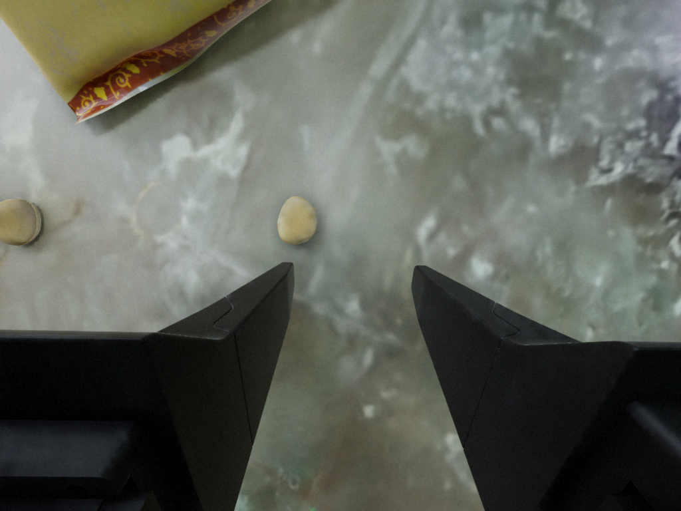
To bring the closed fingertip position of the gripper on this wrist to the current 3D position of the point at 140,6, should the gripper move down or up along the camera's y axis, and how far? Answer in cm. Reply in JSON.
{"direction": "up", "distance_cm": 12.2}

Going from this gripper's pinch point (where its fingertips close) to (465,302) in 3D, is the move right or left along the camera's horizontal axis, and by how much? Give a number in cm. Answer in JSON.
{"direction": "right", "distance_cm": 2.8}

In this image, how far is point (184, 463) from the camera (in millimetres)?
45

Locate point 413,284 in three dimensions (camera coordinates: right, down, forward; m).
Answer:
(0.027, 0.011, 0.109)

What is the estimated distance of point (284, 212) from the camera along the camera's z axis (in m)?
0.175

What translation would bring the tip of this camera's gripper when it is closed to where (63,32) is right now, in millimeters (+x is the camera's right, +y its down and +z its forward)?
(-135, -113, 26)

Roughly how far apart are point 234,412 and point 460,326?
2.25 inches

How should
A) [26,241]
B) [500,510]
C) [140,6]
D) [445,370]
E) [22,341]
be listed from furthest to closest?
[26,241]
[140,6]
[445,370]
[500,510]
[22,341]

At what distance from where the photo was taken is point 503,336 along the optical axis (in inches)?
2.37

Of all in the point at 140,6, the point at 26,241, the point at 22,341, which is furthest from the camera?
the point at 26,241

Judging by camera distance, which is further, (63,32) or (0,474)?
(63,32)

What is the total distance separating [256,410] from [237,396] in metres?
0.016

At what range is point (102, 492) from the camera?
1.42 inches

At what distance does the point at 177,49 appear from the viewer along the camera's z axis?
0.155 m

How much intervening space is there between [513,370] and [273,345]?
6.1cm

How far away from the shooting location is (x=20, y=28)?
13.8cm

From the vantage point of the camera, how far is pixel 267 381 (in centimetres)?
8.2

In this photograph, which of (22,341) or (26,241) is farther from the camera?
(26,241)

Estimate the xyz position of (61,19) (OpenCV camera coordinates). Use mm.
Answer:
(-127, -108, 133)

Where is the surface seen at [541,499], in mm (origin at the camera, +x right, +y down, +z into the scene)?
(35, 43, 51)

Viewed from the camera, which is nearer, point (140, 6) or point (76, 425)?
point (76, 425)

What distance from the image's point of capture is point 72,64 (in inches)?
5.88

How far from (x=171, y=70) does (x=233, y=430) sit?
7.60 inches

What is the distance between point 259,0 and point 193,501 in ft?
0.674

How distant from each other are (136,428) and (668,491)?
68 mm

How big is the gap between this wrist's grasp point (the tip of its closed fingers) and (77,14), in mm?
172

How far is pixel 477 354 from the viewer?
0.224 ft
